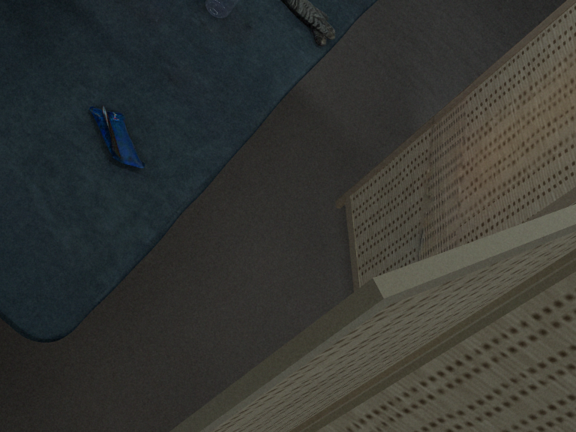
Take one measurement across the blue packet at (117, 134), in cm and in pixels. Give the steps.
Real size: about 12.5 cm
Edges: (103, 105), (132, 165)
Apparent size = sqrt((132 - 103)^2 + (165 - 105)^2) = 67 px
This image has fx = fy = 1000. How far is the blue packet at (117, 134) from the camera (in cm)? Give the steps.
Distance = focal length * real size / apparent size = 1000 * 12.5 / 67 = 186.6 cm
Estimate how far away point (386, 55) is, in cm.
359.9
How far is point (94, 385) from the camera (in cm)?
237.6
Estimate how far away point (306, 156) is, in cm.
313.1
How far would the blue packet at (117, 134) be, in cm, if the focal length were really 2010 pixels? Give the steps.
Distance = focal length * real size / apparent size = 2010 * 12.5 / 67 = 375.0 cm
